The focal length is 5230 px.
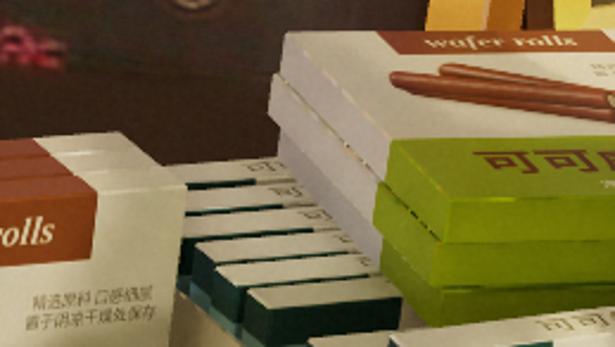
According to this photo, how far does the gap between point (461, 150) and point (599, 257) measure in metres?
0.038

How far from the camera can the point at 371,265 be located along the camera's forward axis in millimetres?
1135

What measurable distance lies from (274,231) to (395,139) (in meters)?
0.041

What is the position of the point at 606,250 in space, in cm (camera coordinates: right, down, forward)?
(6.4, 1.6, 111.4)

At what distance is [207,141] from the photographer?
1.270 meters

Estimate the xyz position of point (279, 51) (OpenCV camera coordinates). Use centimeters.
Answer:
(-0.7, -3.0, 126.3)

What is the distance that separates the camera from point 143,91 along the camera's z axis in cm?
127.1

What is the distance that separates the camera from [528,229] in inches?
43.41

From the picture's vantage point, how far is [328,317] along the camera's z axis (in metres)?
1.113

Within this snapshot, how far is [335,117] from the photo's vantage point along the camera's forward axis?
1151mm

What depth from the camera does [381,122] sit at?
1131 millimetres

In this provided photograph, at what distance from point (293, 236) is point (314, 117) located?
0.101 ft

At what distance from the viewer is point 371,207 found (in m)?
1.131

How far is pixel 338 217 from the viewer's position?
3.791 ft

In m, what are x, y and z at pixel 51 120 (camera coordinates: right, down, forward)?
(-0.063, -0.013, 1.277)
